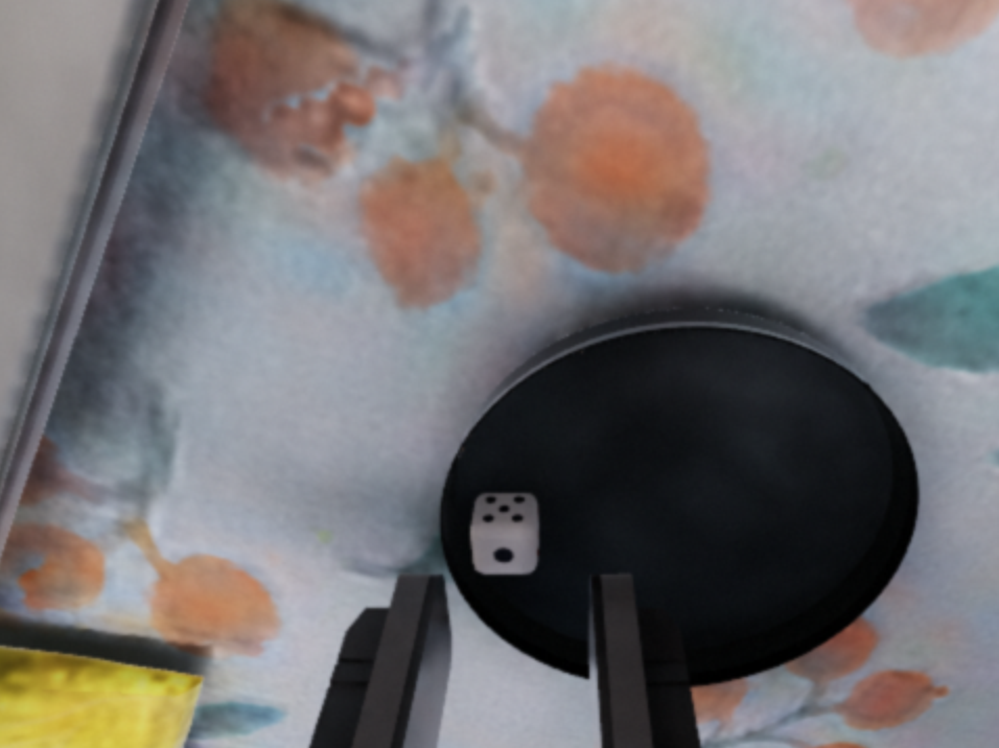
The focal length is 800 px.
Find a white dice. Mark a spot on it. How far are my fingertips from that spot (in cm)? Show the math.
Where the fingertips would meet: pixel (517, 641), depth: about 13.2 cm
White dice: pixel (504, 533), depth: about 14.0 cm
Ahead = object depth - fingertip depth = 14.0 - 13.2 = 0.8 cm
Right of the fingertips: about -0.3 cm
Down from the fingertips: about -1.7 cm
Straight-line distance = sqrt(ahead^2 + right^2 + down^2) = sqrt(0.8^2 + (-0.3)^2 + (-1.7)^2) = 1.9 cm
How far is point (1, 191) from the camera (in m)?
0.075
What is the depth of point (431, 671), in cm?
12.3
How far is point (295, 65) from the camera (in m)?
0.111
